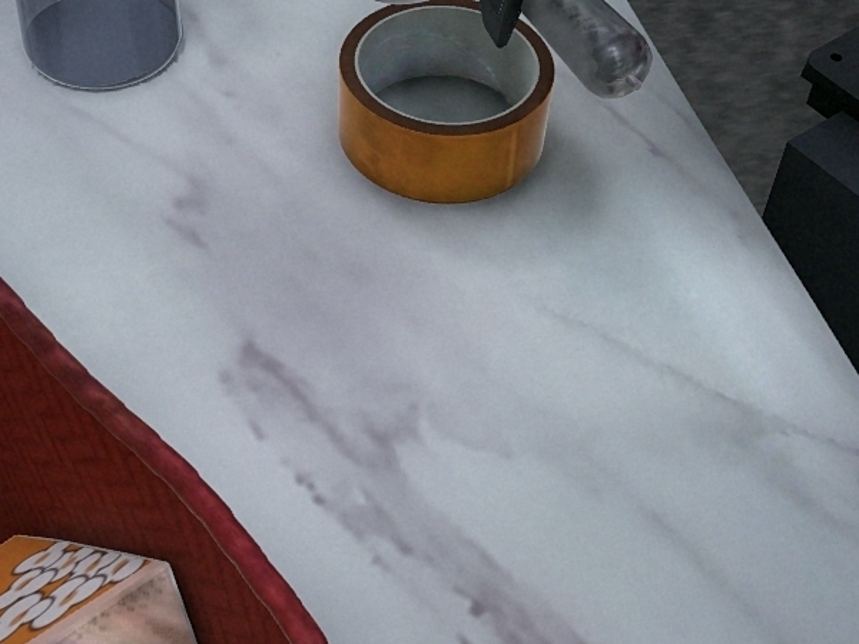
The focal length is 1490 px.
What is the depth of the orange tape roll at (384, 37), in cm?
65.4
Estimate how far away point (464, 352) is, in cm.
60.8
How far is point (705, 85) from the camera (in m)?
1.832
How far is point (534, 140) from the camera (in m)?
0.660
